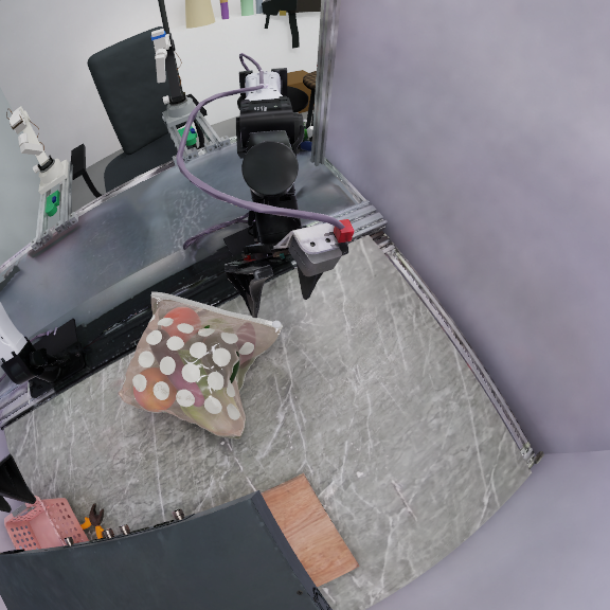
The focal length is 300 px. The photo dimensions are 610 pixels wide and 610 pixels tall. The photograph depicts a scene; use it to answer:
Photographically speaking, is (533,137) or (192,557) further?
(533,137)

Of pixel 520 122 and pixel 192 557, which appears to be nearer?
pixel 192 557

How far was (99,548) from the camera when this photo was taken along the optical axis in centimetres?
16.6

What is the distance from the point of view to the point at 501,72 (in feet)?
0.868

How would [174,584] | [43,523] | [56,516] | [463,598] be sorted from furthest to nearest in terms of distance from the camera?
[43,523] → [56,516] → [463,598] → [174,584]

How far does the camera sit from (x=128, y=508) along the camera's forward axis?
0.426m

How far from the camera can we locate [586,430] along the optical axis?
363mm

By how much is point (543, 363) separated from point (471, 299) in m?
0.210

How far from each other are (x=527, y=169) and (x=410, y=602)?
29.14 inches

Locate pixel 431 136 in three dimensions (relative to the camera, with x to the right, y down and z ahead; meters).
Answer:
(0.232, -0.311, 0.458)

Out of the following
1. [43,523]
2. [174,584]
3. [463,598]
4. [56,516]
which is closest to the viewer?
[174,584]

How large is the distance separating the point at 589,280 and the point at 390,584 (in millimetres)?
633

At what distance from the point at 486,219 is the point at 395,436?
1.420ft

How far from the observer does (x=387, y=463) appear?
49.3 centimetres

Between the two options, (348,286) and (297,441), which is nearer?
(297,441)

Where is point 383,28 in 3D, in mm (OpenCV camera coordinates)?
(145, -515, 375)

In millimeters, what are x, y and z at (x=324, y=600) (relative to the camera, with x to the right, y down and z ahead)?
(17, 273, 180)

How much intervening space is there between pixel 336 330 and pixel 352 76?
572mm

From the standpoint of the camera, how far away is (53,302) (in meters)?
0.607

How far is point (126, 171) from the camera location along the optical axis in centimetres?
120.2

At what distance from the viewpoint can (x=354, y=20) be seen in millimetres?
413

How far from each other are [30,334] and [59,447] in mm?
323

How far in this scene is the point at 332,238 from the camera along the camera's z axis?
1.009 ft
